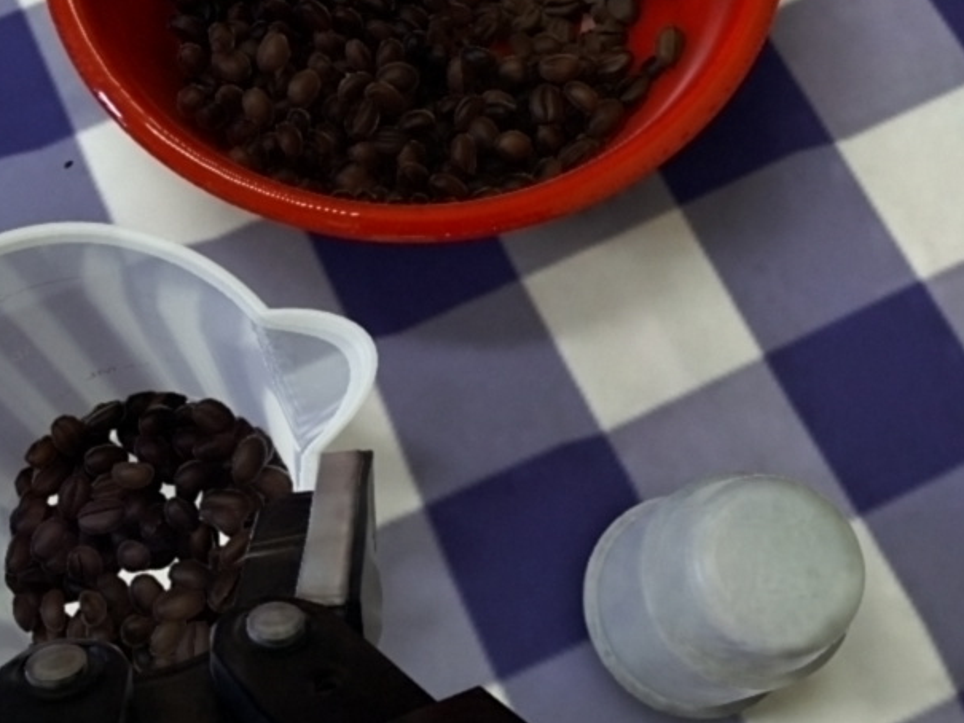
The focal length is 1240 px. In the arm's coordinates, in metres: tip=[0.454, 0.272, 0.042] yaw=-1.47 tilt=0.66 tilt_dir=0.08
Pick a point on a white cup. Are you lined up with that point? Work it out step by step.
White cup: at (714, 625)
Going straight down, the gripper lands at: (565, 576)
Gap right in the picture ≈ 0.016 m
Gap up in the picture ≈ -0.016 m
Picture right, in the arm's axes = (cos(yaw), sin(yaw)) = (cos(-1.47), sin(-1.47)) = (0.101, -0.995)
Picture up, in the arm's axes = (-sin(yaw), cos(yaw)) = (0.995, 0.101)
Move = gap right × picture right + gap up × picture up = 0.016 × (0.101, -0.995) + (-0.016) × (0.995, 0.101) = (-0.014, -0.018) m
Target = tip + move = (0.454, 0.272) + (-0.014, -0.018) = (0.440, 0.254) m
Length of the move = √((-0.014)² + (-0.018)²) = 0.023 m
Lined up (within 0.02 m)? 0.023 ≥ 0.02, so no
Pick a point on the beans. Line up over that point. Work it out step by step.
Beans: at (134, 521)
Going straight down, the gripper lands at: (565, 576)
Gap right in the picture ≈ -0.092 m
Gap up in the picture ≈ 0.010 m
Picture right, in the arm's axes = (cos(yaw), sin(yaw)) = (cos(-1.47), sin(-1.47)) = (0.101, -0.995)
Picture up, in the arm's axes = (-sin(yaw), cos(yaw)) = (0.995, 0.101)
Move = gap right × picture right + gap up × picture up = -0.092 × (0.101, -0.995) + 0.010 × (0.995, 0.101) = (0.001, 0.093) m
Target = tip + move = (0.454, 0.272) + (0.001, 0.093) = (0.455, 0.365) m
Length of the move = √(0.001² + 0.093²) = 0.093 m
Lined up to begin with (within 0.02 m)? 0.093 ≥ 0.02, so no
